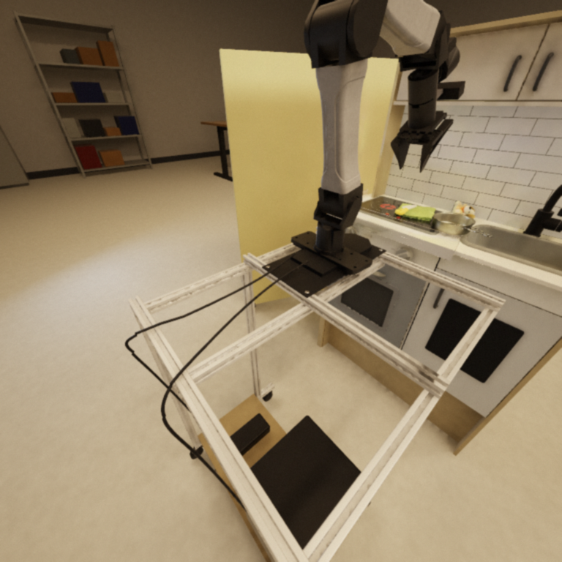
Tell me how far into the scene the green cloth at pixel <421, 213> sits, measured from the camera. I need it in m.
0.775
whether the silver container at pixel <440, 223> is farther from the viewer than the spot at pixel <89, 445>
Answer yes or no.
no
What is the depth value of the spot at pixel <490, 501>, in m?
0.752
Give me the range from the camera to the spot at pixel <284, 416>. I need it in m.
0.956
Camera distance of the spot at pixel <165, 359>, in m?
0.360
